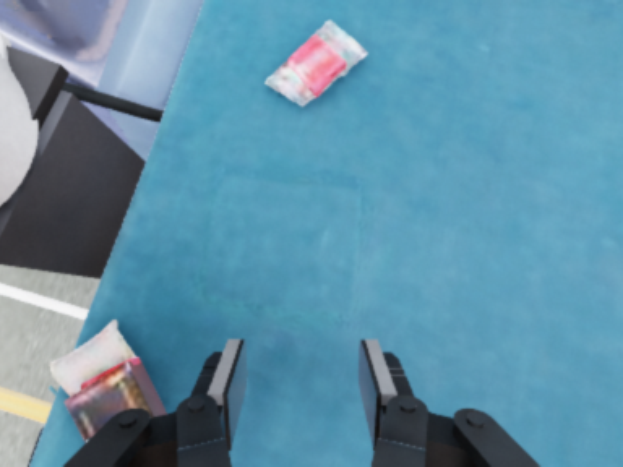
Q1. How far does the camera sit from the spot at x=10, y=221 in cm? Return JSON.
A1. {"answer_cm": 29.4}

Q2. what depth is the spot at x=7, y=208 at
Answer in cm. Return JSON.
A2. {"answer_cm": 29.3}

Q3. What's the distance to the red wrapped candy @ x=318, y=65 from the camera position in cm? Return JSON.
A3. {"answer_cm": 30.4}

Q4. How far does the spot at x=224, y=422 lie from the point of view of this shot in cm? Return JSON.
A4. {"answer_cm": 13.2}

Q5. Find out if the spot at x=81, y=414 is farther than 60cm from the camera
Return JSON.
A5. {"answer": false}

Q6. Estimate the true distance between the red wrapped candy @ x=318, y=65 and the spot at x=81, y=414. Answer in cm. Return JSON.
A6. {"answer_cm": 28.5}

